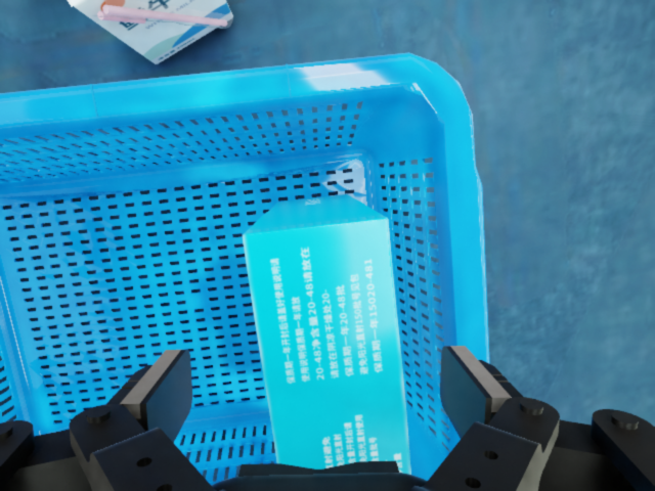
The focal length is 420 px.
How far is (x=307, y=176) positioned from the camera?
0.301 metres

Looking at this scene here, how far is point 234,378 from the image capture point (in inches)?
12.79

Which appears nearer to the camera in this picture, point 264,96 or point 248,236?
point 248,236

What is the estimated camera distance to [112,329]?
31.5 centimetres

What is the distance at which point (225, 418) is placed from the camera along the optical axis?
0.328 meters

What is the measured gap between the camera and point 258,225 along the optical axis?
0.167 metres

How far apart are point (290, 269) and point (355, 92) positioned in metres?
0.097

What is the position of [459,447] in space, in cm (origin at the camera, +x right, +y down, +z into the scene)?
(2.4, 3.7, 7.8)

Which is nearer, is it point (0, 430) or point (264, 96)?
point (0, 430)

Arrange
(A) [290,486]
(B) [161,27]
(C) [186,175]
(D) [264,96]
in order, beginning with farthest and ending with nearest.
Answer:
1. (C) [186,175]
2. (B) [161,27]
3. (D) [264,96]
4. (A) [290,486]

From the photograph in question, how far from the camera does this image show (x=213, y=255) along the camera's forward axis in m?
0.308

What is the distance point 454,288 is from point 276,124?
0.419 feet

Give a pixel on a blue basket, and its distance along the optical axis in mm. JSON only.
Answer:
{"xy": [415, 96], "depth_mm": 202}

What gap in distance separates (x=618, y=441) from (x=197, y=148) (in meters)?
0.240

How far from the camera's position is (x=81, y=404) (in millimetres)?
323

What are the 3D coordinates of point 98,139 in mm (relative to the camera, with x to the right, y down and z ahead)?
(-120, -55, 222)

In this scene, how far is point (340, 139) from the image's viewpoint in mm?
272

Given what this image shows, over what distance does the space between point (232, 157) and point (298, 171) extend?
0.152 ft

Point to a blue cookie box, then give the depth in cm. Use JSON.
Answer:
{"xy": [334, 375], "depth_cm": 15.6}
